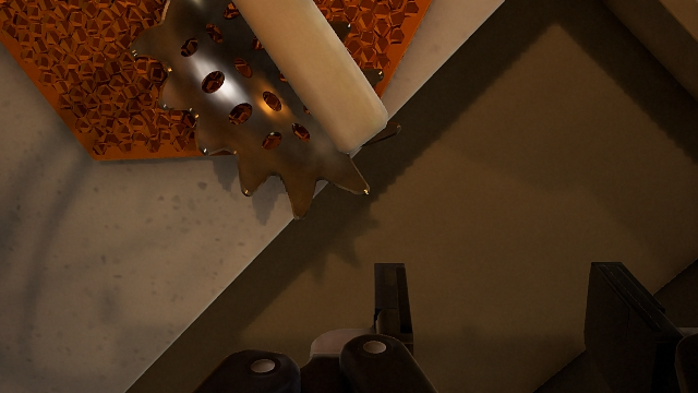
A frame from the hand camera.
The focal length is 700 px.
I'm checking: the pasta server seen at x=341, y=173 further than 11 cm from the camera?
yep
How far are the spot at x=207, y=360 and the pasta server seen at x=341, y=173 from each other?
32.3 cm
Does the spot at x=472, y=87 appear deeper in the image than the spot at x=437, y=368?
nope
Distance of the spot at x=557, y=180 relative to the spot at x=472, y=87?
8.4 cm
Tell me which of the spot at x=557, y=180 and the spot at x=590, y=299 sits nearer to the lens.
the spot at x=590, y=299
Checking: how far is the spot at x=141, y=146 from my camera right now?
26.0 cm
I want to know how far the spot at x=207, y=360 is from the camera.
51.5 cm
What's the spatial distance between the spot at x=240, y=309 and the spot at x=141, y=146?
25.9 cm
